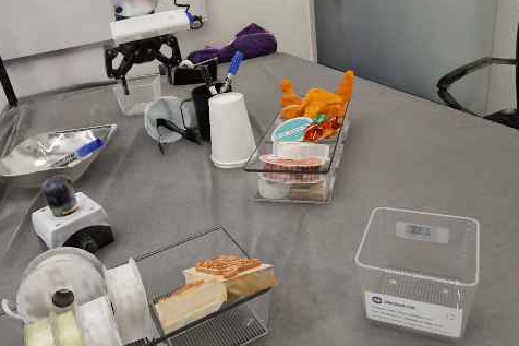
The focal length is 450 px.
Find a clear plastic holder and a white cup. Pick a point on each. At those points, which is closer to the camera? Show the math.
Clear plastic holder: at (401, 293), depth ≈ 39.5 cm
White cup: at (231, 111), depth ≈ 75.6 cm
Depths: 39.5 < 75.6
Closer to the camera: clear plastic holder
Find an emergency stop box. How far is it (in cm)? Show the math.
Location: (58, 228)
Edges: (35, 234), (97, 203)
Span in pixels = √((97 − 35)² + (234 − 203)²) = 69 px
Real span ≈ 9.4 cm
Distance from the camera = focal length × real span ÷ span in pixels = 450 × 9.4 ÷ 69 = 61.3 cm
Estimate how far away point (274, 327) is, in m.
0.45
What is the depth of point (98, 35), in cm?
143.7
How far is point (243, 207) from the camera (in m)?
0.66
